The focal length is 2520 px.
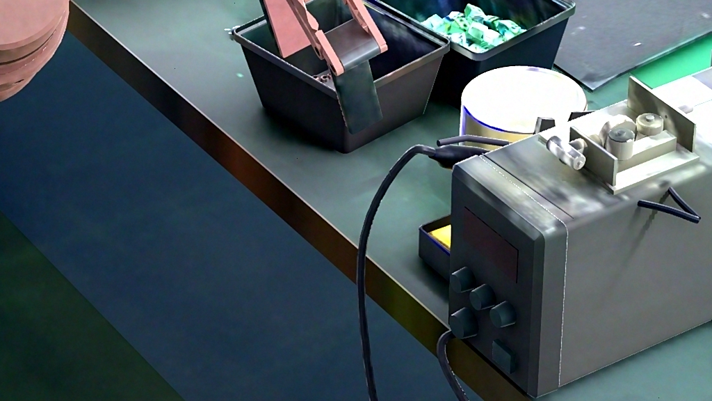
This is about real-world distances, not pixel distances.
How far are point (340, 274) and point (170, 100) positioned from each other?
1.004 meters

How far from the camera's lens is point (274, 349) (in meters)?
2.650

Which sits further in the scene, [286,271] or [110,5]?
[286,271]

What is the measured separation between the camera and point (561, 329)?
1.453m

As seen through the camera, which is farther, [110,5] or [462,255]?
[110,5]

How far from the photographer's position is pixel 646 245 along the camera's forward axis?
146.2 cm

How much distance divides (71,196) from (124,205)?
2.56 inches

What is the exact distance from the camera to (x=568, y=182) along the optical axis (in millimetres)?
1449

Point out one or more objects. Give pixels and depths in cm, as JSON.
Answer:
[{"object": "soldering iron cord", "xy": [368, 228], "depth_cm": 154.2}]

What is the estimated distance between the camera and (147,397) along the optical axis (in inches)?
101.77

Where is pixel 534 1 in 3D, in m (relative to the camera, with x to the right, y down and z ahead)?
(0.125, -0.139, 1.770)

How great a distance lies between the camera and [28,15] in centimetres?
103.3

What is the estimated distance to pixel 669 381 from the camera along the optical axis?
4.906 ft

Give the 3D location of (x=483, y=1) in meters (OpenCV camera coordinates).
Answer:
(0.092, -0.142, 1.809)

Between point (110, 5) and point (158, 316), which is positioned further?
point (158, 316)

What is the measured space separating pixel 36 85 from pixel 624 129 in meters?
1.724

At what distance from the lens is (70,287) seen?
274.0 cm

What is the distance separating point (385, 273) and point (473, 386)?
0.099 m
